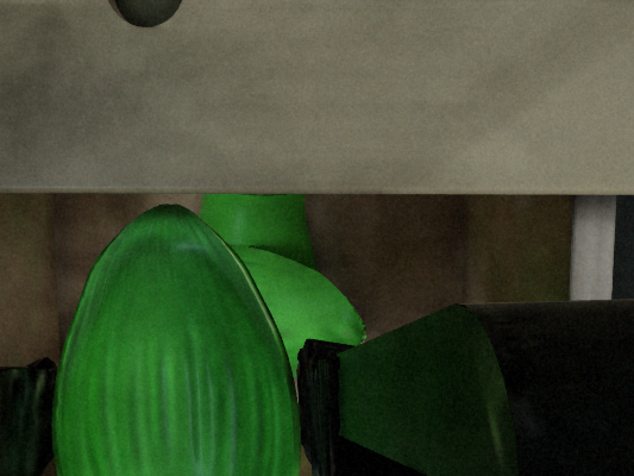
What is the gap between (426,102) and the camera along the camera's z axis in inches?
3.25

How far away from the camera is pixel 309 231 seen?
18.2 centimetres

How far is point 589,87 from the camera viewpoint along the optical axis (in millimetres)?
82

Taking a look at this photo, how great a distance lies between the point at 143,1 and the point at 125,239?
0.106 ft

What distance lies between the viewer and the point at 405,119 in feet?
0.272

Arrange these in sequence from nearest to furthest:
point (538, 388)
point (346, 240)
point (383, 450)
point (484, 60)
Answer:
point (538, 388) < point (383, 450) < point (484, 60) < point (346, 240)

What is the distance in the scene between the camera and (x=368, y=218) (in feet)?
0.593

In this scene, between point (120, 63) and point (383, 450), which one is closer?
point (383, 450)

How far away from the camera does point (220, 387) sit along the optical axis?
0.108 m

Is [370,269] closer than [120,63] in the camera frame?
No

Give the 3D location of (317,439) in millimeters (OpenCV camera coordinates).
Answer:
(0, 26, 96)

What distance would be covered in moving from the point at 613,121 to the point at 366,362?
4.1 cm

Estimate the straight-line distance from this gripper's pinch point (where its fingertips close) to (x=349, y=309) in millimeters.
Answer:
63

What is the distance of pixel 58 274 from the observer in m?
0.184

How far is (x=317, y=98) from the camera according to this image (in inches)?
3.26

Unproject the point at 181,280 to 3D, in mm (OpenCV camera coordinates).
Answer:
(-19, 6, 103)

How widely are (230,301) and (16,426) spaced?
32mm

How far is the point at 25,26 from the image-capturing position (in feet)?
0.271

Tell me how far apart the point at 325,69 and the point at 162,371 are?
0.052 meters

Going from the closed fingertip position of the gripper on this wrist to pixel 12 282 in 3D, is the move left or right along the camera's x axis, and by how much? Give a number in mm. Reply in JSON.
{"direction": "left", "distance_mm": 46}

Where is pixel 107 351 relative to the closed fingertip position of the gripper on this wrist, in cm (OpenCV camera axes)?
(-1.0, -0.5, -0.5)

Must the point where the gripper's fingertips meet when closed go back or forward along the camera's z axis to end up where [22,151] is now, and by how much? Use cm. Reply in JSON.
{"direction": "back", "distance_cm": 2.5}

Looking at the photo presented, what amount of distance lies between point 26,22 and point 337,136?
3.7 centimetres

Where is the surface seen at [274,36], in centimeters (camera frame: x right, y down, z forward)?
(-0.5, -2.2, 8.2)

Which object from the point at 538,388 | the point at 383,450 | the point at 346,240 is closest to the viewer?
the point at 538,388

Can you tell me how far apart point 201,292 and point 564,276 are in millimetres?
50
